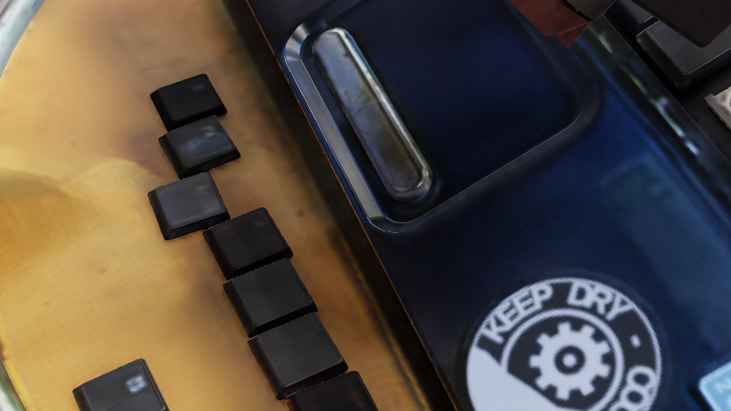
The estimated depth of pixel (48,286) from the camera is 10.1 in.
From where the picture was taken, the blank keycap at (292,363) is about 9.3 in away.
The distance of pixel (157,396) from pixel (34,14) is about 6.0 in.
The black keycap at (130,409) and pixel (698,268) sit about 4.8 in from each other.
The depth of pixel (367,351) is 9.5 in.
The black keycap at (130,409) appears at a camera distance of 9.0 in.
